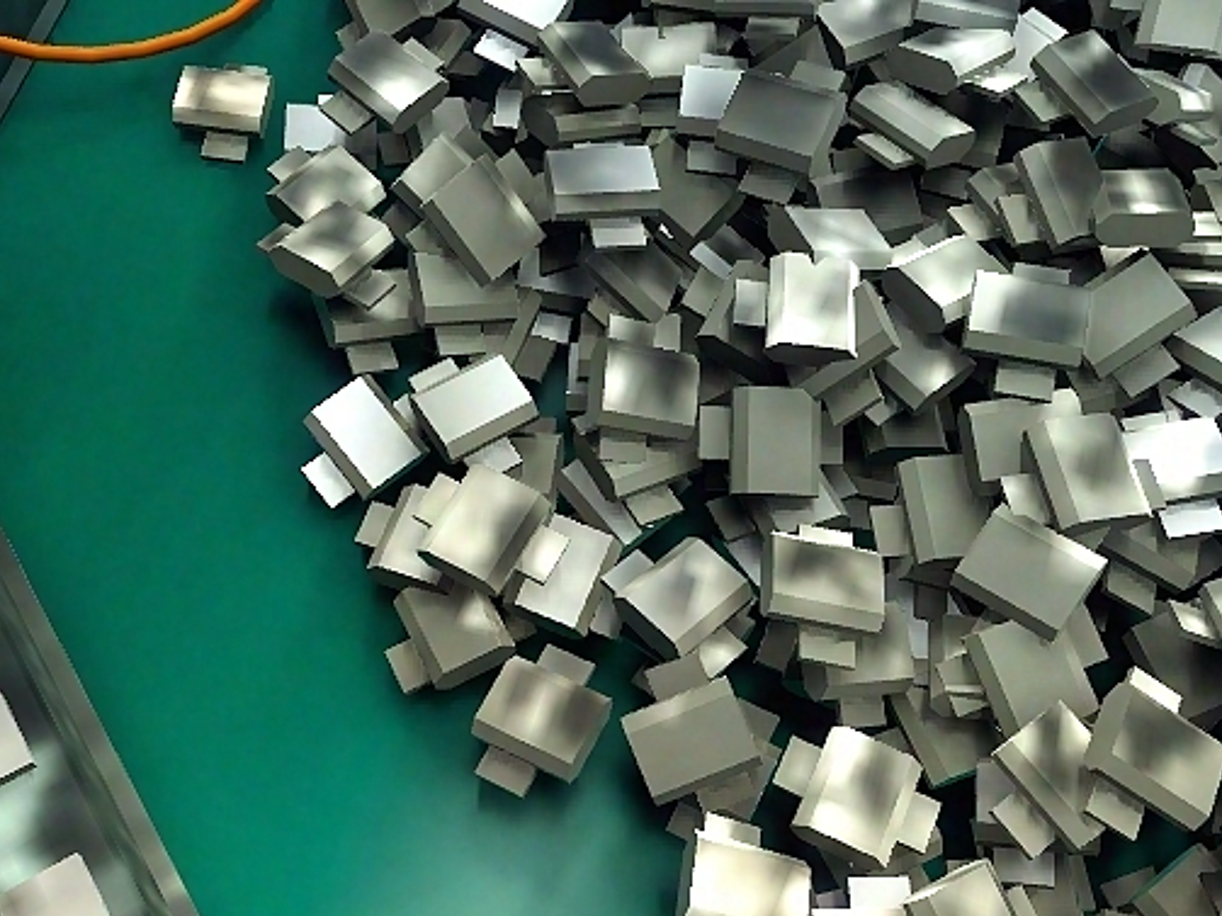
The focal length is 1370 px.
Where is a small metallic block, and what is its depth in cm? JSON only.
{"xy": [807, 295], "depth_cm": 12.7}
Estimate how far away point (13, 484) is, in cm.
14.1
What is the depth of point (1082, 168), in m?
0.131
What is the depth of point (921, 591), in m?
0.130
